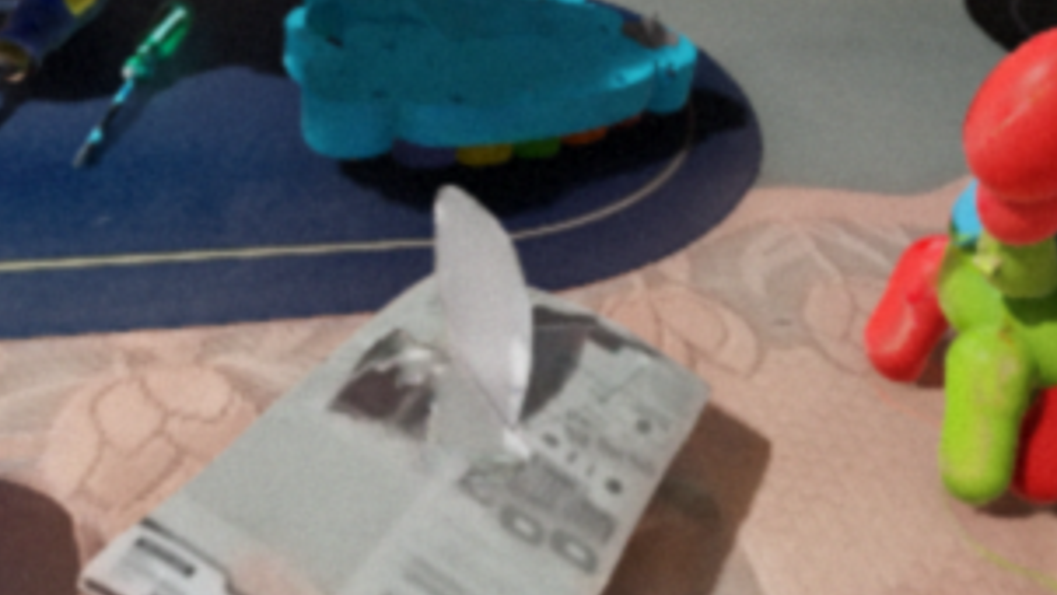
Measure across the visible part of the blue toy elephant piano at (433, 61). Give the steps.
Physical size ≈ 16.6 cm
Edge pixels: (283, 56), (692, 70)
Size in pixels = √((692 − 283)² + (70 − 56)²) = 409 px
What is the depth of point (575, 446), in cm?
20.1
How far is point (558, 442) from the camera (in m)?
0.201
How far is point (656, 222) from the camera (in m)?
0.330
